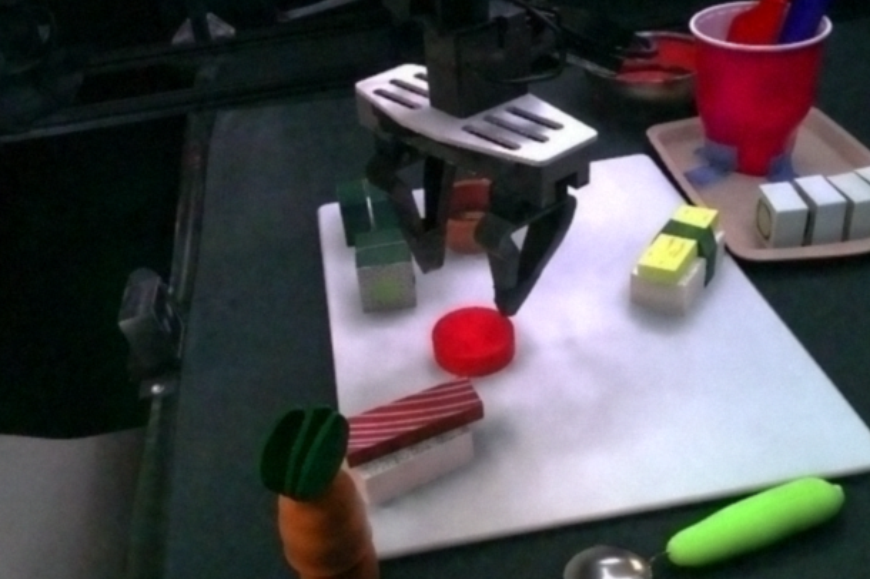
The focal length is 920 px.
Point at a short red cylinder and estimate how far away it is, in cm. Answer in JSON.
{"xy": [479, 344], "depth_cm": 54.7}
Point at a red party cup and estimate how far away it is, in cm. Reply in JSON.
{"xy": [735, 84], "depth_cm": 66.8}
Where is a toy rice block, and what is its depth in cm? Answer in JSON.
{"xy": [372, 488], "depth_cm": 46.6}
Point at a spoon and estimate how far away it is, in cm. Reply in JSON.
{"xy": [799, 506], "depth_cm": 42.8}
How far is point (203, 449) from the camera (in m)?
0.532
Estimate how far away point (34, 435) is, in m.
1.447
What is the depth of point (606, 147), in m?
0.793
